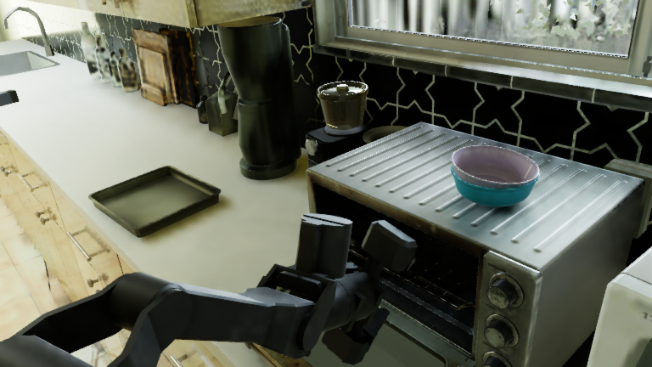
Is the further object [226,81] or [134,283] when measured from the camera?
[226,81]

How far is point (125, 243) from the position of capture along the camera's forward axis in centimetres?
116.9

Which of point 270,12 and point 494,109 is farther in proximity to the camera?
point 270,12

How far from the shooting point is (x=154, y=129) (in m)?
1.881

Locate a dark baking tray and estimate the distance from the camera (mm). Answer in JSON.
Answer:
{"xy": [158, 192], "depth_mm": 1394}

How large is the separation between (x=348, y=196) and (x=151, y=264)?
1.732 feet

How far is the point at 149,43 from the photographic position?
214.0 centimetres

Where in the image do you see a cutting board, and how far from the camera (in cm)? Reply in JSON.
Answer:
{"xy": [162, 46], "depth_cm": 205.1}

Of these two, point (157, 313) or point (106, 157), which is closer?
point (157, 313)

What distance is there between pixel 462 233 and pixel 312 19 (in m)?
0.908

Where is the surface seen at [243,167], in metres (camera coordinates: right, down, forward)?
(-0.234, -0.044, 1.433)

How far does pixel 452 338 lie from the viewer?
727mm

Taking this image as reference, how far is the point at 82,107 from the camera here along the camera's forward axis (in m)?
2.222

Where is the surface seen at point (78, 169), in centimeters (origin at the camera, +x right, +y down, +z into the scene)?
(-77.5, -4.4, 158.9)

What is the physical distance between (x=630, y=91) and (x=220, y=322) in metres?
0.787

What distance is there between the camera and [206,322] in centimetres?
38.2

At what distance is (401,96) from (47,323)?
1.004 m

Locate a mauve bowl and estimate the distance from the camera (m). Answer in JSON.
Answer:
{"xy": [491, 169], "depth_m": 0.750}

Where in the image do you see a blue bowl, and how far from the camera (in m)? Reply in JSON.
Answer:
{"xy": [510, 200], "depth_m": 0.665}

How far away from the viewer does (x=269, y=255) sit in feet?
3.549

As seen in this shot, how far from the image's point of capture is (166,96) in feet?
6.939
